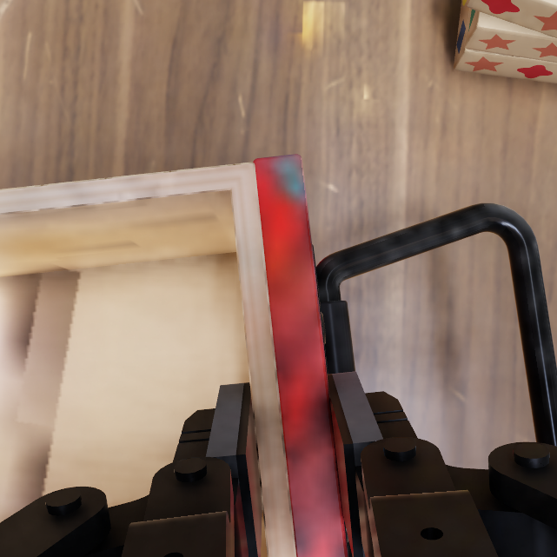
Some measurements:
Find the real distance, not the image one, between the surface at x=0, y=323 and the surface at x=248, y=401. Measure in metres. A rough figure will do.

Going straight from the surface at x=0, y=323 to the surface at x=248, y=401 covers 0.12 metres.

What's the distance to the surface at x=165, y=504 from the camera position, in metres? A rough figure will do.

By my estimate, the surface at x=165, y=504 is 0.11 metres from the camera.

Give me the depth of the surface at x=164, y=341. Measure in metres. A rough figure will do.

In camera coordinates, the surface at x=164, y=341 has a depth of 0.23 metres.

The surface at x=164, y=341 and the surface at x=275, y=129: distance, in metres? A rough figure will do.

From the surface at x=164, y=341 to the surface at x=275, y=129 it is 0.10 metres.

Compared with the surface at x=96, y=371, is the surface at x=4, y=106 closer to the camera? Return a boolean.

false

Now determine: the surface at x=275, y=129 or the surface at x=248, y=401, which is farther from the camera?

As for the surface at x=275, y=129 and the surface at x=248, y=401, the farther away is the surface at x=275, y=129.

Quick sanity check: the surface at x=0, y=323 more than 0.14 metres out from the camera? Return a boolean.

true

